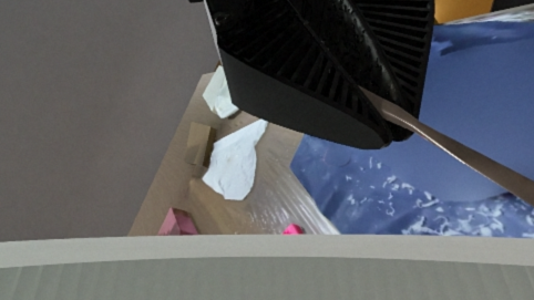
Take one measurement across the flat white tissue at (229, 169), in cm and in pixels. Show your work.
True span: about 15.4 cm
Edges: (223, 197), (239, 129)
Span in the image = sqrt((239 - 223)^2 + (197 - 129)^2) = 70 px
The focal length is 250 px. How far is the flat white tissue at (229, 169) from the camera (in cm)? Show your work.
Depth = focal length * true span / span in the image = 250 * 15.4 / 70 = 55.0 cm
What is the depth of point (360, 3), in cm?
7.4
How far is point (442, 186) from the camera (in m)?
0.22
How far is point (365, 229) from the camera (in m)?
0.26
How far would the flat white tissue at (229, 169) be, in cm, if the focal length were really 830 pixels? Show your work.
Depth = focal length * true span / span in the image = 830 * 15.4 / 70 = 182.6 cm
